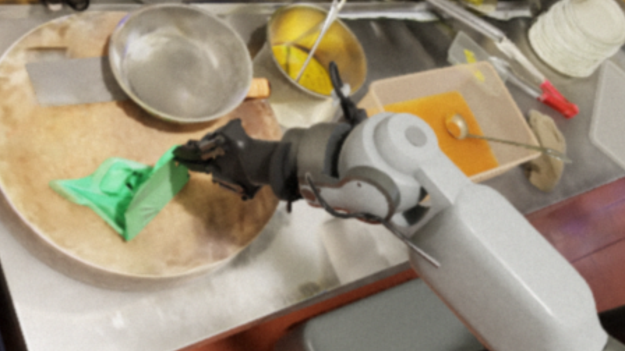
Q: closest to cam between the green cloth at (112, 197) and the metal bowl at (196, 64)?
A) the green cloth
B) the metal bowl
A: A
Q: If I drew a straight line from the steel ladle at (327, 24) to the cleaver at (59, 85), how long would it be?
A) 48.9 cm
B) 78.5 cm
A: A
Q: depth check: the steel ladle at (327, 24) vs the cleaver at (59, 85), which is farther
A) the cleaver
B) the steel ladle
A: B
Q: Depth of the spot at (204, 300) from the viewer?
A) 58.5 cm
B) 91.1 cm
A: B
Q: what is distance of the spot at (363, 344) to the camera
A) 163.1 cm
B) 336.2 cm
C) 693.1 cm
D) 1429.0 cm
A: A
